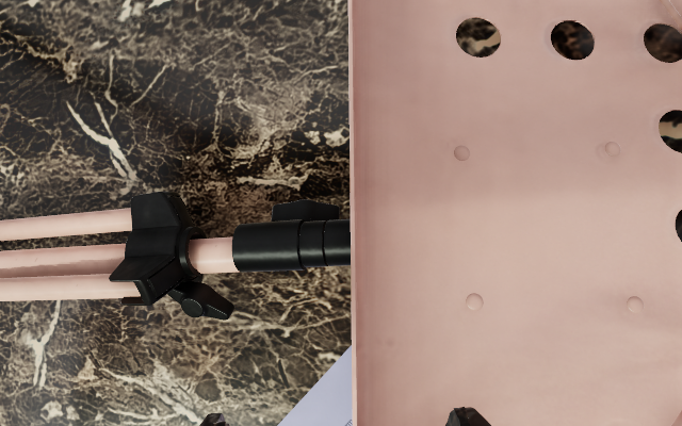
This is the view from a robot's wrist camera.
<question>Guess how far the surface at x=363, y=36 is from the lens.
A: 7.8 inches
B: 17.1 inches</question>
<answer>A</answer>
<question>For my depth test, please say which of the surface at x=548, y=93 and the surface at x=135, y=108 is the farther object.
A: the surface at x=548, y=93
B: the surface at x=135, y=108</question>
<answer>B</answer>
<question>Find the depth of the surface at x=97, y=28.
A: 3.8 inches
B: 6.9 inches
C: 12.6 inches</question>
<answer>C</answer>
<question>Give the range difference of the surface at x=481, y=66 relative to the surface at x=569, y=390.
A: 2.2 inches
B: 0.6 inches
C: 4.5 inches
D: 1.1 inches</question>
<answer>D</answer>
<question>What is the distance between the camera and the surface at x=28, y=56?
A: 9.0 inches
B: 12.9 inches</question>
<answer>B</answer>
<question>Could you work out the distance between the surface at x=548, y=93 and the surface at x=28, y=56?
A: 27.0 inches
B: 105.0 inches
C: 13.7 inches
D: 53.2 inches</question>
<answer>C</answer>
